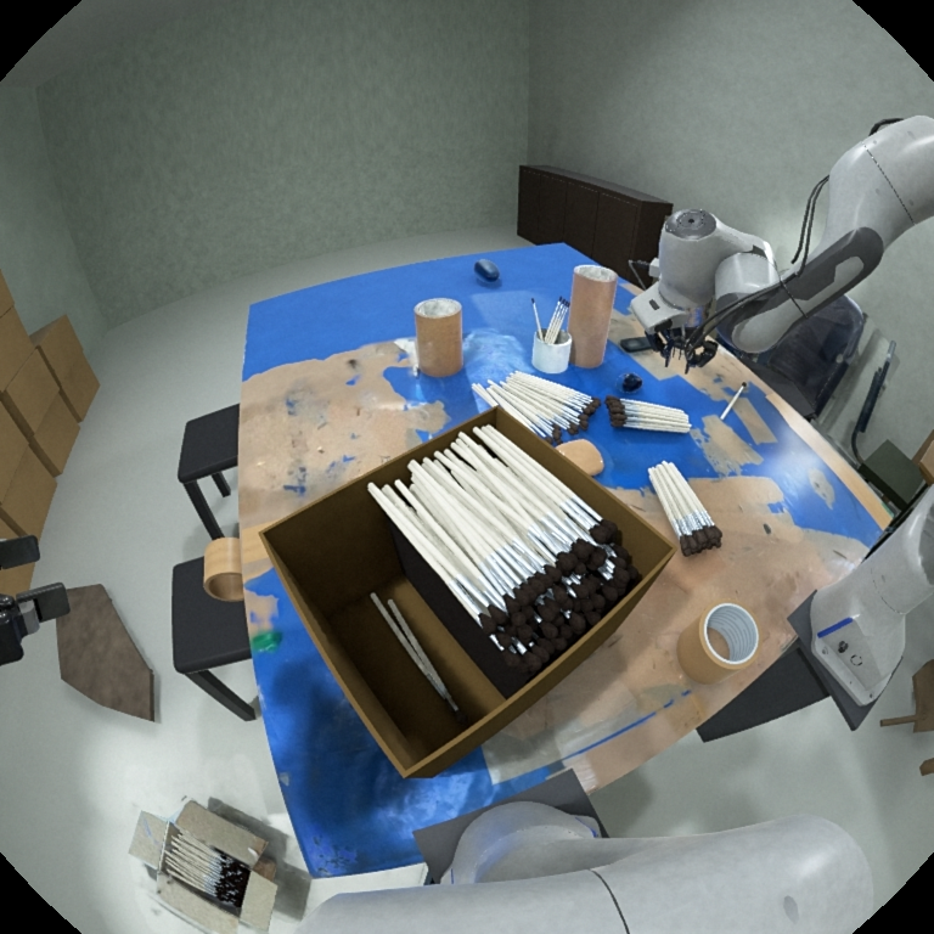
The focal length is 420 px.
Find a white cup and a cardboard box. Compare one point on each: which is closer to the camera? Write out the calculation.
White cup: pixel (552, 361), depth: about 87.3 cm
Cardboard box: pixel (203, 819), depth: about 67.3 cm
Depths: 67.3 < 87.3
Closer: cardboard box
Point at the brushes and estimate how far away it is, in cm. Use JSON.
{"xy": [490, 575], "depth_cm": 35.7}
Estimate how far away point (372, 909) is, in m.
0.087
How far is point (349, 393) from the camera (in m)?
0.862
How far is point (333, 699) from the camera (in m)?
0.447
